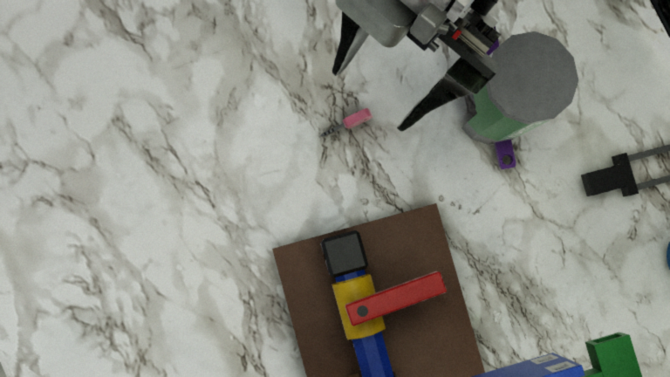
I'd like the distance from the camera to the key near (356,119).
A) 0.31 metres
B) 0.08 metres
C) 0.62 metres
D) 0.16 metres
C

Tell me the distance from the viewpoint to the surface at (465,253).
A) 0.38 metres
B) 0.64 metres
B

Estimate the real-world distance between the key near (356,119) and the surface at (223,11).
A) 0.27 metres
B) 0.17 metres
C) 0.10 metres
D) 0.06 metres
B

